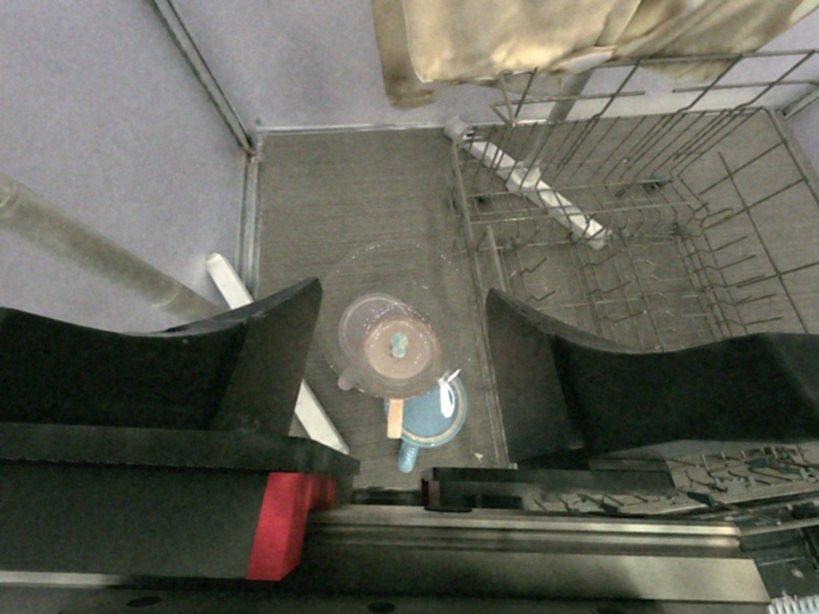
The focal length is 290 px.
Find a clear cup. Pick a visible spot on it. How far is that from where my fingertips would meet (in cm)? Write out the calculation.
Where the fingertips would meet: pixel (403, 281), depth ≈ 14.2 cm
Clear cup: pixel (381, 346), depth ≈ 22.3 cm
Forward = object depth - fingertip depth = 22.3 - 14.2 = 8.1 cm
Right of the fingertips ≈ -1.9 cm
Down from the fingertips ≈ 4.2 cm
Distance = √(forward² + right² + down²) = √(8.1² + (-1.9)² + 4.2²) = 9.3 cm
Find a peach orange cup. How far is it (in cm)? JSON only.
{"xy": [392, 423], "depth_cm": 29.7}
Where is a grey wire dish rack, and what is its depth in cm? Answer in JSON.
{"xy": [458, 197], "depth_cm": 38.4}
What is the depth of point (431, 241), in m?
0.52
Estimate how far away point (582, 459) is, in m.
0.08
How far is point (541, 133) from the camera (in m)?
0.45
